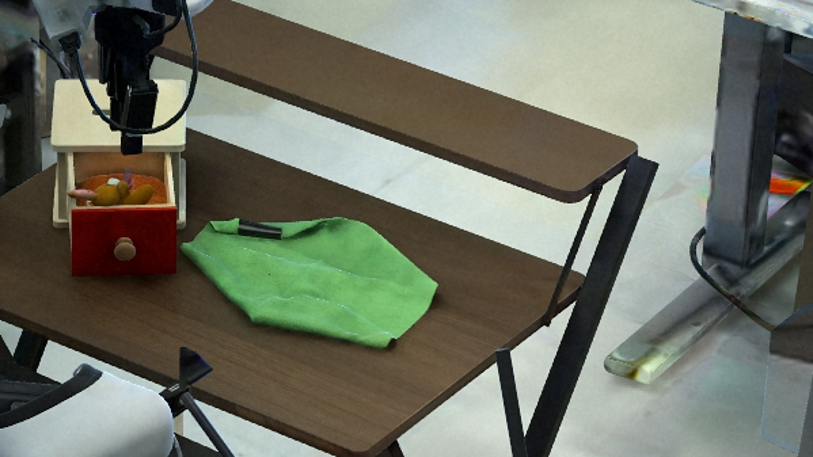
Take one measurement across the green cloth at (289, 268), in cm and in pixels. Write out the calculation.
Real span ≈ 29.5 cm
Edges: (180, 247), (432, 297)
Span in pixels = √((432 − 180)² + (297 − 247)²) = 257 px
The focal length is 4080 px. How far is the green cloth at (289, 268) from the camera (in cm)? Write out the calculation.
Distance from the camera = focal length × real span ÷ span in pixels = 4080 × 29.5 ÷ 257 = 468.3 cm
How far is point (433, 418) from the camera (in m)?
5.569
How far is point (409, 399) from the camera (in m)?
4.310
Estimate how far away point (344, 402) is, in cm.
429.9
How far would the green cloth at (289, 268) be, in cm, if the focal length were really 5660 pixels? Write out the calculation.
Distance from the camera = focal length × real span ÷ span in pixels = 5660 × 29.5 ÷ 257 = 649.7 cm
